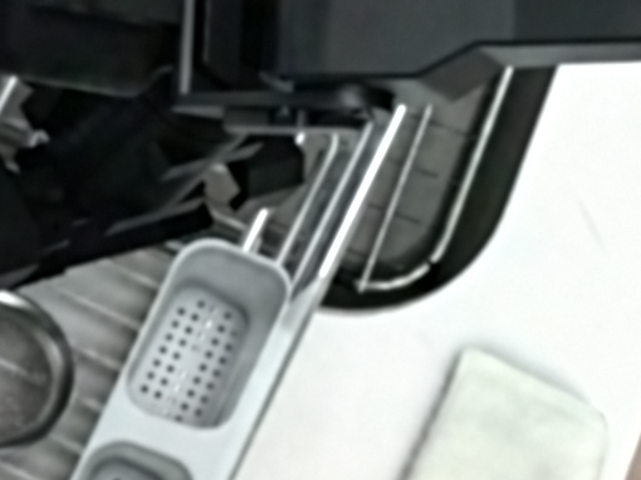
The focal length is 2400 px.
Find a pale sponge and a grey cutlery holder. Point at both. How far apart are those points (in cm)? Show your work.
Pale sponge: pixel (510, 478), depth ≈ 102.4 cm
Grey cutlery holder: pixel (210, 270), depth ≈ 99.9 cm
Gap in the image plane ≈ 15.3 cm
Depth gap = 102.4 - 99.9 = 2.5 cm
Total distance = sqrt(gap in the image plane^2 + depth gap^2) = sqrt(15.3^2 + 2.5^2) = 15.5 cm
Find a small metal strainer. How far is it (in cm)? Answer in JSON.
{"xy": [60, 385], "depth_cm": 100.3}
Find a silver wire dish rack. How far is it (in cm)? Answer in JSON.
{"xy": [353, 161], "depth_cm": 100.4}
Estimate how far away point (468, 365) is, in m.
1.040
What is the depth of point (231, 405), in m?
0.951
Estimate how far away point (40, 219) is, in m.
0.903
